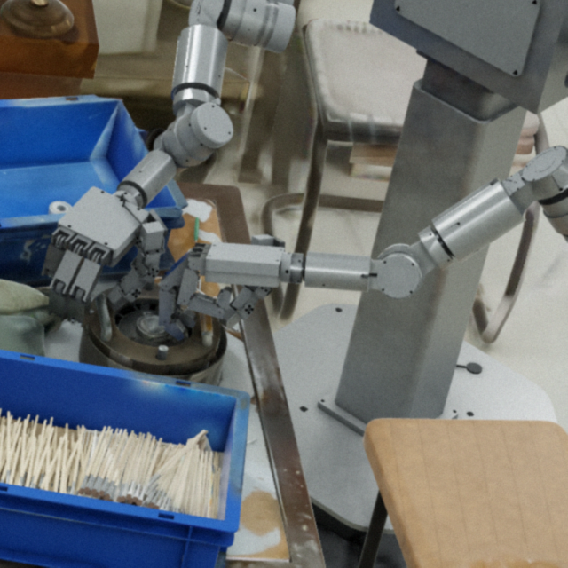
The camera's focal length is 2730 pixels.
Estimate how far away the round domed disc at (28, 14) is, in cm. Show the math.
Real size ≈ 12.9 cm
Endpoints: (0, 14), (72, 14)
Size in pixels = 72 − 0 = 72 px
Depth = focal length × real size ÷ size in pixels = 2730 × 12.9 ÷ 72 = 489.1 cm
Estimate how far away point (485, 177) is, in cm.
419.3
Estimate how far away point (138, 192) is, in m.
3.877
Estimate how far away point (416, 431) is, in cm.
415.3
